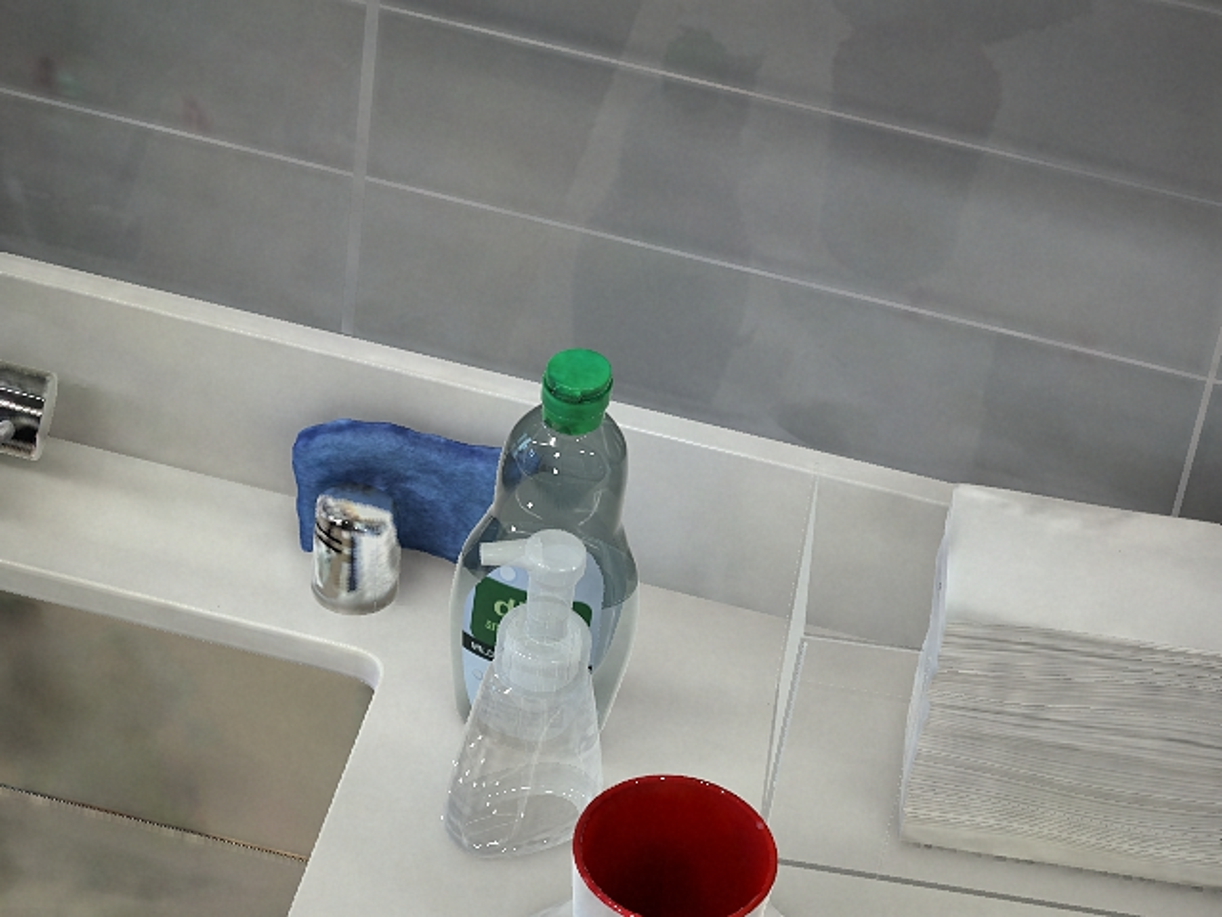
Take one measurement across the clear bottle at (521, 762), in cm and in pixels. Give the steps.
True span: about 6.9 cm
Edges: (455, 756), (600, 770)
Span in pixels = sqrt((600 - 455)^2 + (770 - 756)^2) = 146 px
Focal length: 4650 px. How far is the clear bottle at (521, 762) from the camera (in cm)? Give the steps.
Distance = focal length * true span / span in pixels = 4650 * 6.9 / 146 = 219.8 cm
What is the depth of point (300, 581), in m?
2.252
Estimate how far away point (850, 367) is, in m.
2.164
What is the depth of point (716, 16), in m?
2.043
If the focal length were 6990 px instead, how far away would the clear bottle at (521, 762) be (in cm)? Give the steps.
Distance = focal length * true span / span in pixels = 6990 * 6.9 / 146 = 330.3 cm
